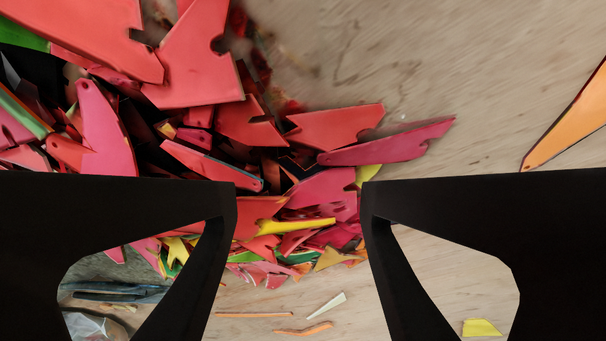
**Question:** From the wrist cam's point of view, where is the grey slip joint pliers near (154,296) relative to the gripper's aim, horizontally and vertically?
**Answer:** left 15.5 centimetres, then down 17.0 centimetres

**Question:** to point at the orange strip near (250,314) how must the gripper move in left right and up down
**Answer:** left 7.1 centimetres, then down 25.4 centimetres

**Question:** image from the wrist: is it up or down to get on point (155,86)
**Answer:** up

**Question:** Measure how far point (176,48) sits above or below the gripper's centerline in the wrist view.
**Answer:** up 5.5 centimetres

**Question:** By how much, and which way, is point (155,86) off to the side of the gripper?
**Answer:** left 7.1 centimetres

